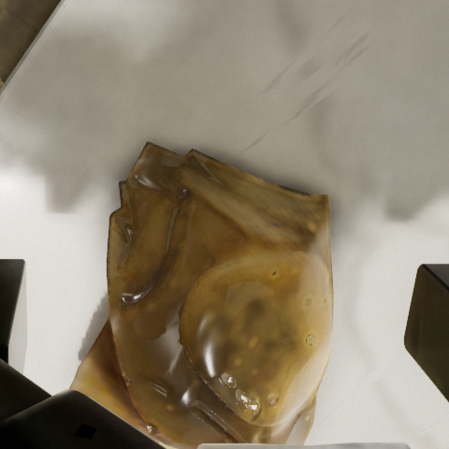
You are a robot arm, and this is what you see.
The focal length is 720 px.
Would the hand remain short of the spot at x=369, y=266 following a 8 cm forward move along its axis? Reply YES or NO. Answer: NO
The gripper needs to line up with the spot at x=369, y=266; what side-to-side move does that take? Roughly is fine. Reply in plain English. Answer: I'd say 5 cm right.
